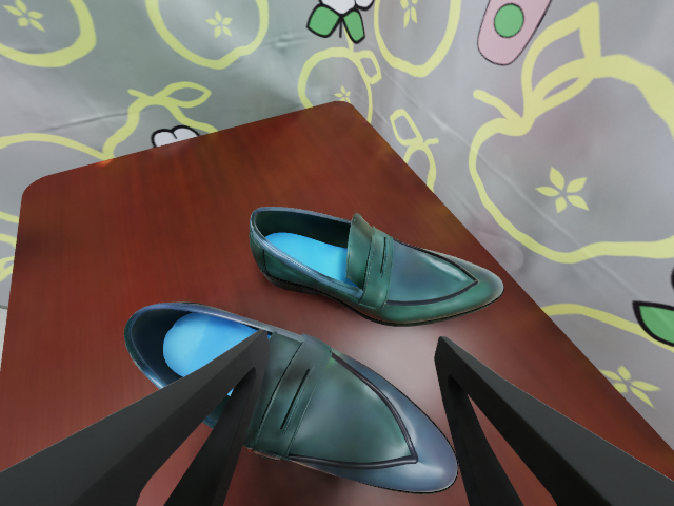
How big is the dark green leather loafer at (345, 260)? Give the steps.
True size ≈ 27.3 cm
Edge pixels: (249, 225), (481, 309)
Apparent size = √((481 − 249)² + (309 − 225)²) = 247 px
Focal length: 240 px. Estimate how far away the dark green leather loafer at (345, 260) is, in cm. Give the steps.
Distance from the camera = focal length × true size ÷ apparent size = 240 × 27.3 ÷ 247 = 26.5 cm
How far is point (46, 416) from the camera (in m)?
0.240
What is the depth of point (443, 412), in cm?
25.6
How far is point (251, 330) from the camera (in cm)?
25.9
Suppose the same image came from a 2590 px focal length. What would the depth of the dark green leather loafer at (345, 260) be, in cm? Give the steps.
Distance from the camera = focal length × true size ÷ apparent size = 2590 × 27.3 ÷ 247 = 286.3 cm
